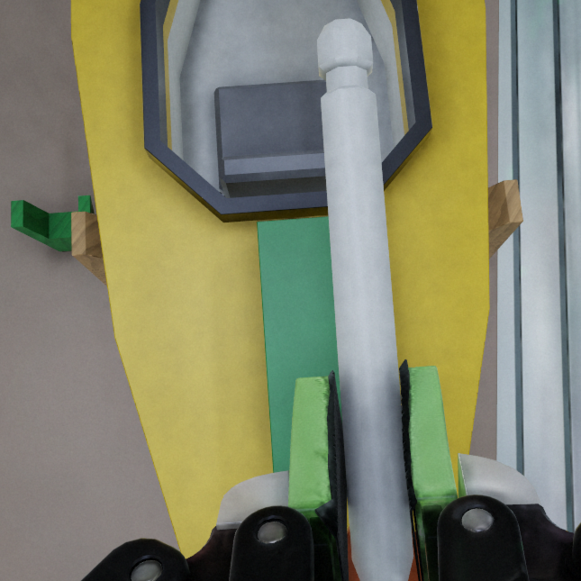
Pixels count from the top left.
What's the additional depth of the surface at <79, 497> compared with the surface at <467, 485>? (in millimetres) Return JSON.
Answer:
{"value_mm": 228}
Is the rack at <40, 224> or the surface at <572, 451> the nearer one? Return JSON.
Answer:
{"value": "rack at <40, 224>"}
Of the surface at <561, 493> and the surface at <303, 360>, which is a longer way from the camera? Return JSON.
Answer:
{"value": "surface at <561, 493>"}
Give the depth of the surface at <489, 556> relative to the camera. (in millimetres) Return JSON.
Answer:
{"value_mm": 109}
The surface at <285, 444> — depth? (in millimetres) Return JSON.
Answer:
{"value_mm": 207}
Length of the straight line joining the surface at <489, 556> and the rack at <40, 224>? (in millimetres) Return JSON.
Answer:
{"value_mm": 287}
